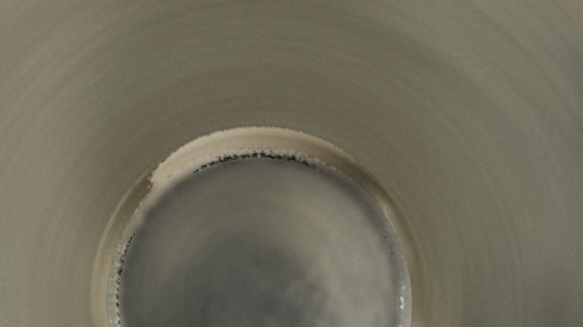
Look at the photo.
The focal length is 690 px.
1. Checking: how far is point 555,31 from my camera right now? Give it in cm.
6.5
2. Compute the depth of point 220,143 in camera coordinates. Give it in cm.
11.3
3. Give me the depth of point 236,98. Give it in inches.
4.2
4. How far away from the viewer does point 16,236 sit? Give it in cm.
8.4
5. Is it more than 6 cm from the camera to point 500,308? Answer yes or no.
yes
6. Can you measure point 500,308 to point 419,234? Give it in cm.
1.9
